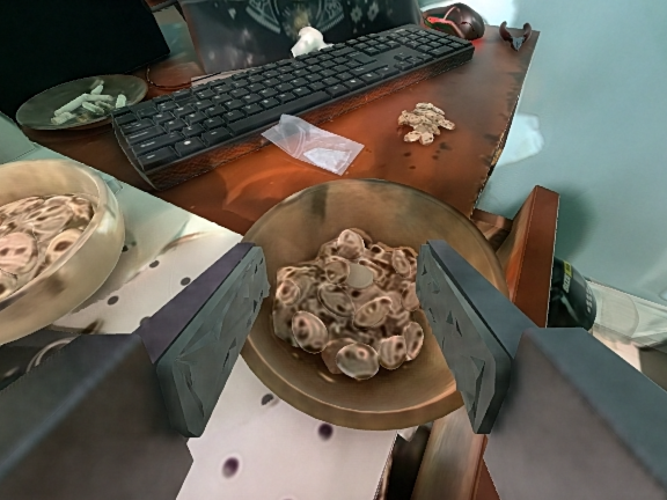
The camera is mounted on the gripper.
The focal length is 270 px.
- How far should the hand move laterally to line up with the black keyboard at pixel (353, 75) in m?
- 0.009 m to the right
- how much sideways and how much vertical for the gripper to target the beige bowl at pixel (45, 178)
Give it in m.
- 0.163 m to the left and 0.010 m up
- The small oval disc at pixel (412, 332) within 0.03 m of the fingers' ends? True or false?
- False
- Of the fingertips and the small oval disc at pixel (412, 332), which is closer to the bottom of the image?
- The small oval disc at pixel (412, 332)
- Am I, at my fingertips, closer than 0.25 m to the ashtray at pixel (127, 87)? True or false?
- False
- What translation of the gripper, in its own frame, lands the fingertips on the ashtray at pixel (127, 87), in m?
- 0.262 m to the left, 0.082 m up and 0.311 m forward
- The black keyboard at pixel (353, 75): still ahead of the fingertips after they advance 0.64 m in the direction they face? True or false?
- False
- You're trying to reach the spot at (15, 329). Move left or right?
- Left
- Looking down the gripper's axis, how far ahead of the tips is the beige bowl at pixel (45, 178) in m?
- About 0.087 m
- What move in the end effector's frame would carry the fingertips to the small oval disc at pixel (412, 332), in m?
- 0.028 m to the right, 0.040 m down and 0.021 m forward
